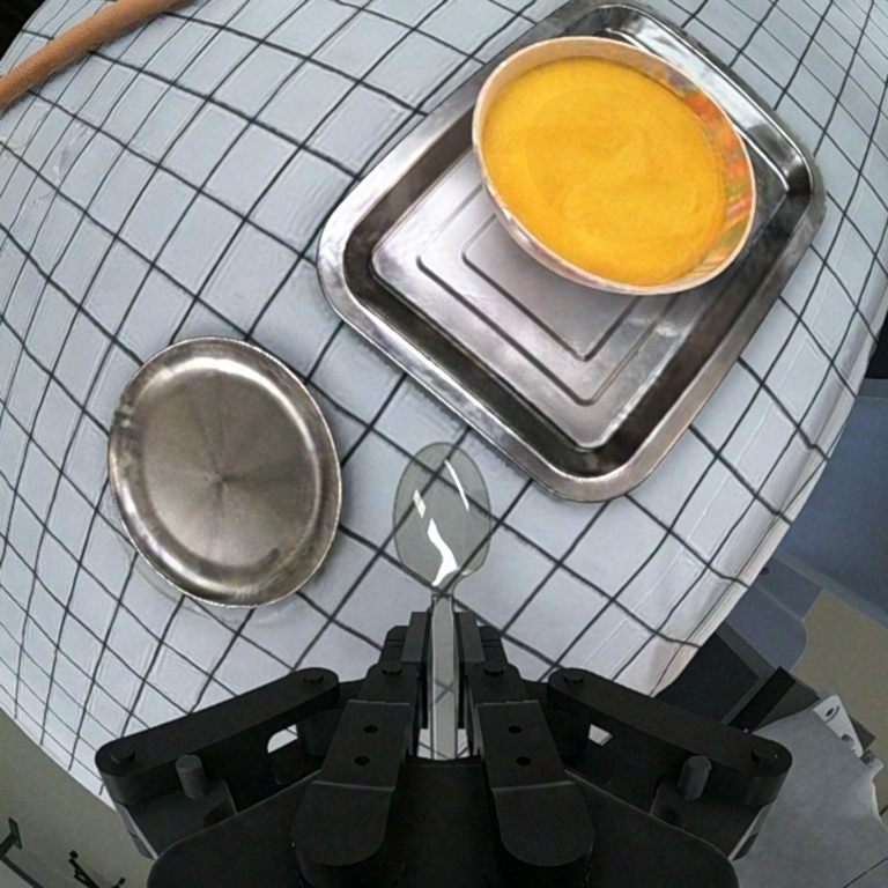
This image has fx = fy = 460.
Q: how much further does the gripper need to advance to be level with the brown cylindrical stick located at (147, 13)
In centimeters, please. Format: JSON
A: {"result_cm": 4.0}
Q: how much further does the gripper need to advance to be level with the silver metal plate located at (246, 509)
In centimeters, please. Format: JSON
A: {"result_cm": 8.2}
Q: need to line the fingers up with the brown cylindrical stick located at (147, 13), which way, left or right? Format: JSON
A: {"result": "left"}
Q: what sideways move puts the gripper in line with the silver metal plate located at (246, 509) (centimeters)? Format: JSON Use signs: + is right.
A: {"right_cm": -9.9}
